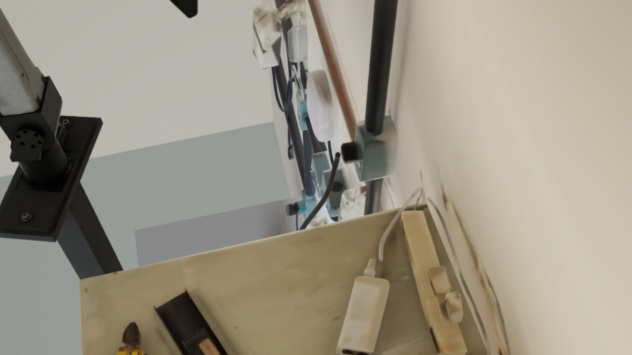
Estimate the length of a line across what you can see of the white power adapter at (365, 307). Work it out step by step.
Physical span ≈ 4.1 cm
Edge pixels: (348, 305), (383, 311)
Span in the image = √((383 − 348)² + (311 − 305)²) = 36 px
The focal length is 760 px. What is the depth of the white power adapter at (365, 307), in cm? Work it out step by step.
Depth = focal length × physical span ÷ span in the image = 760 × 4.1 ÷ 36 = 86.6 cm
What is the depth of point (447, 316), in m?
0.87
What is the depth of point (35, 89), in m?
0.95
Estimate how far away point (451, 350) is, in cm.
85.5
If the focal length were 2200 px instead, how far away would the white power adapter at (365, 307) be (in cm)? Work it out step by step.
Depth = focal length × physical span ÷ span in the image = 2200 × 4.1 ÷ 36 = 250.6 cm
